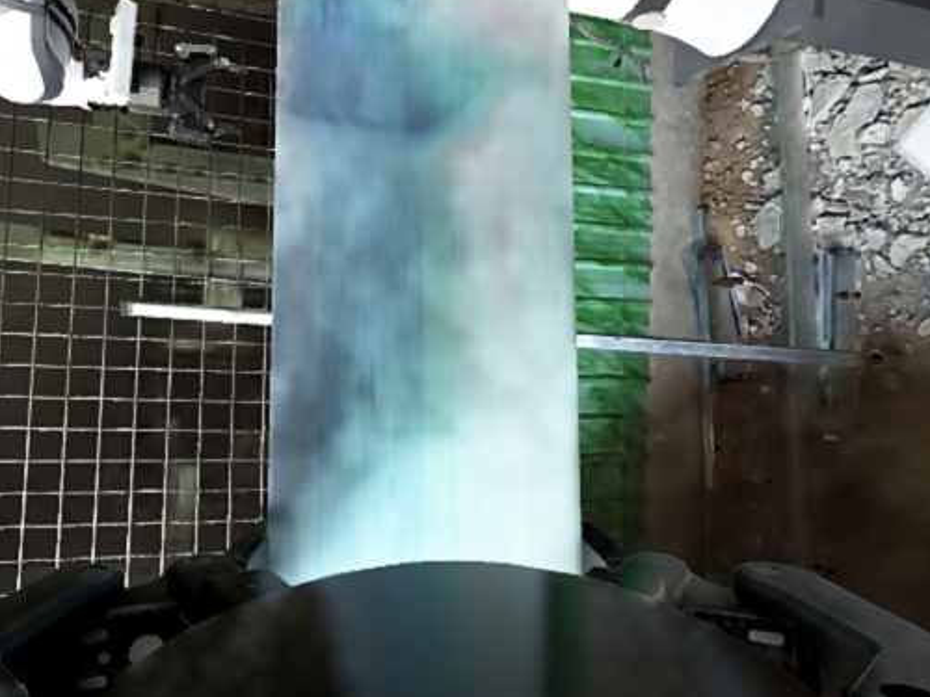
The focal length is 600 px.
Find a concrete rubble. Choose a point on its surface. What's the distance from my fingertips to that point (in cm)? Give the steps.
Where the fingertips would meet: at (424, 549), depth ≈ 16.9 cm
Concrete rubble: at (850, 134), depth ≈ 108.0 cm
Ahead = object depth - fingertip depth = 108.0 - 16.9 = 91.1 cm
Right of the fingertips ≈ 78.1 cm
Down from the fingertips ≈ -39.7 cm
Straight-line distance = √(ahead² + right² + down²) = √(91.1² + 78.1² + (-39.7)²) = 126.4 cm
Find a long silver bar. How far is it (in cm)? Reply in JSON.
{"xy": [704, 346], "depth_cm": 104.3}
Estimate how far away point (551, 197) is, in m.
0.15
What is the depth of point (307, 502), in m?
0.14
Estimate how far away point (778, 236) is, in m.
1.26
